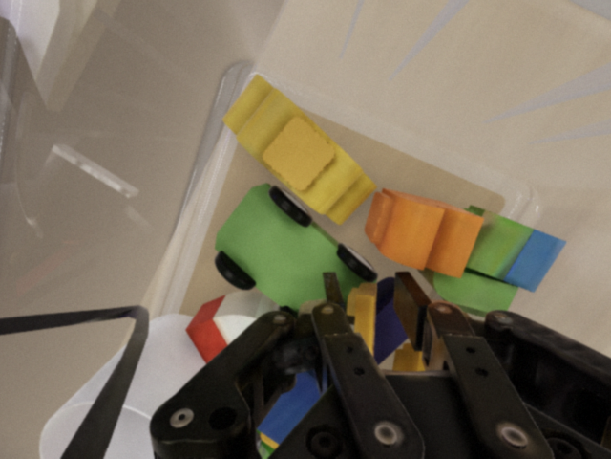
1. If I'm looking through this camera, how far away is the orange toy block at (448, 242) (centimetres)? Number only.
15.2
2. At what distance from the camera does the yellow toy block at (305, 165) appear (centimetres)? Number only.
14.6
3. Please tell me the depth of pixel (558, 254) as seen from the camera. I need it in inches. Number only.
6.6
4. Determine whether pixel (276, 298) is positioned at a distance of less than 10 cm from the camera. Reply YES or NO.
NO
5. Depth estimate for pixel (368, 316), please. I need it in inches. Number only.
6.2
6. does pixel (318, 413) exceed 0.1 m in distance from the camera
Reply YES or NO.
NO
